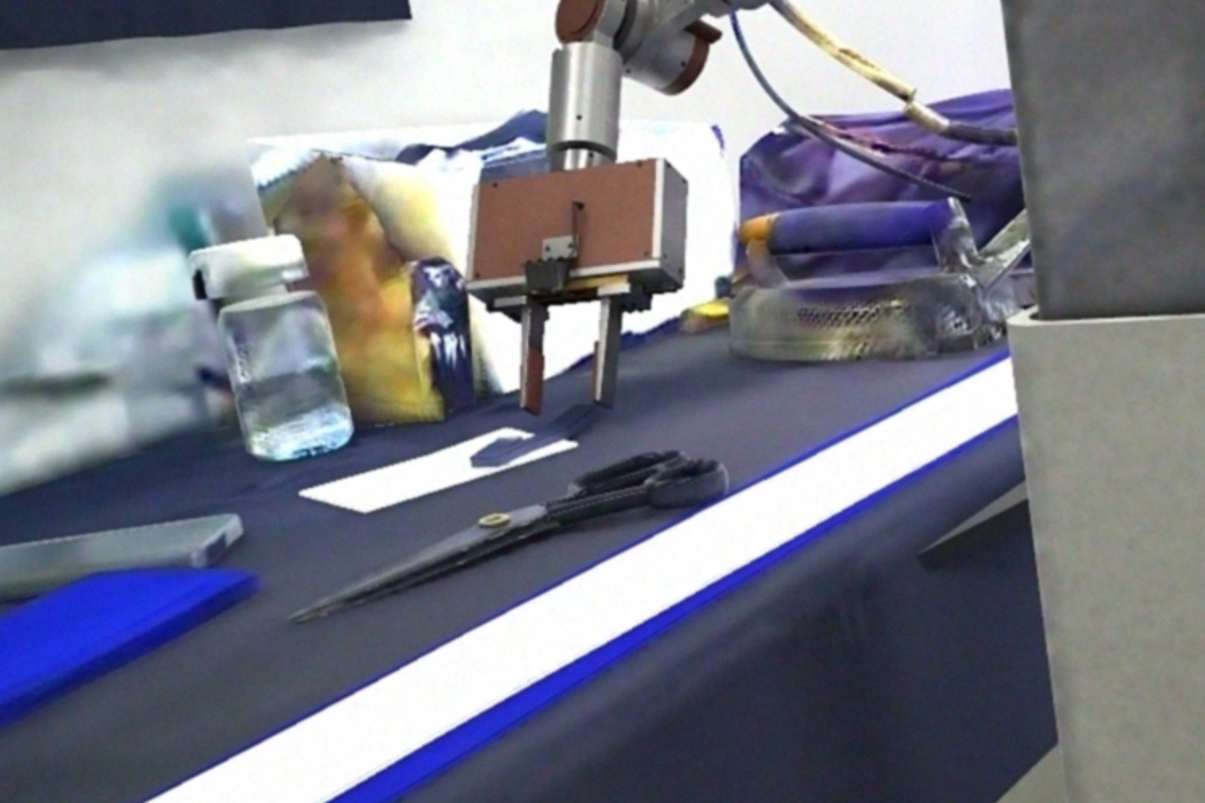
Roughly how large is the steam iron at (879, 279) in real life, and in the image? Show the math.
True size ≈ 21.5 cm
Edges: (741, 288), (1009, 271)
Size in the image = √((1009 - 741)² + (288 - 271)²) = 269 px
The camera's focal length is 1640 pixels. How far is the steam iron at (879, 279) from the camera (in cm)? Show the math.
Distance = focal length · true size / size in the image = 1640 · 21.5 / 269 = 131.1 cm
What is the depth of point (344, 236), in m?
1.263
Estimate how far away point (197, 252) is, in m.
1.166
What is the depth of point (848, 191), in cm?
149.0
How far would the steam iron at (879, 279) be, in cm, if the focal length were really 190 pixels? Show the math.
Distance = focal length · true size / size in the image = 190 · 21.5 / 269 = 15.2 cm
